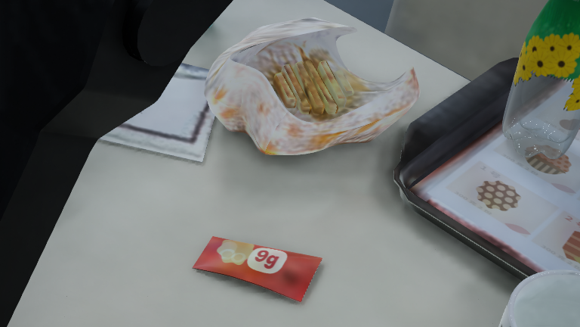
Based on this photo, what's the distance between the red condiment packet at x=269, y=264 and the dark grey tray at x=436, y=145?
Approximately 7.8 in.
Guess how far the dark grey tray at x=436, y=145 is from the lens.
Approximately 33.6 in.
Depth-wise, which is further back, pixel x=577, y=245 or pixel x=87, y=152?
Pixel x=577, y=245.
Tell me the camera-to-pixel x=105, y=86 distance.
Approximately 15.0 in.
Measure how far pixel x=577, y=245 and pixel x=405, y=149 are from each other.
Approximately 6.1 in.
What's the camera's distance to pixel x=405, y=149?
Approximately 33.0 in.
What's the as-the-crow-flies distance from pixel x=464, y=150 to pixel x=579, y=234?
Approximately 4.9 in.
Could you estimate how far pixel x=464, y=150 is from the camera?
Approximately 34.4 in.
